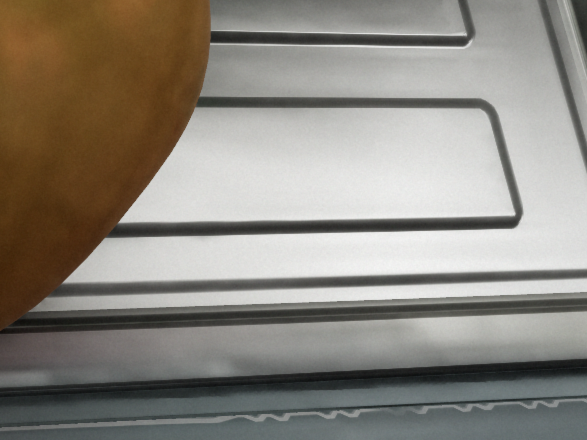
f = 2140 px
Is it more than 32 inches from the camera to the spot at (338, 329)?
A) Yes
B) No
B)
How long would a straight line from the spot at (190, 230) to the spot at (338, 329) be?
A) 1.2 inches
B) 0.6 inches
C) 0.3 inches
A)
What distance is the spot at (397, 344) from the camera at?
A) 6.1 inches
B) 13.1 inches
B)
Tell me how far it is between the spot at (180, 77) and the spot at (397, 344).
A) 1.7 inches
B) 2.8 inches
B)
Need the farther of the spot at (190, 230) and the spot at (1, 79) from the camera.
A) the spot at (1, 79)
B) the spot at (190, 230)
B)
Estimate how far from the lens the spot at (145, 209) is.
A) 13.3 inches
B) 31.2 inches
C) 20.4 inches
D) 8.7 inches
A)
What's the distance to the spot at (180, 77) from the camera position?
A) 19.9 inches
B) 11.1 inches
B)
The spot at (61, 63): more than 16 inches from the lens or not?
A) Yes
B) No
B)
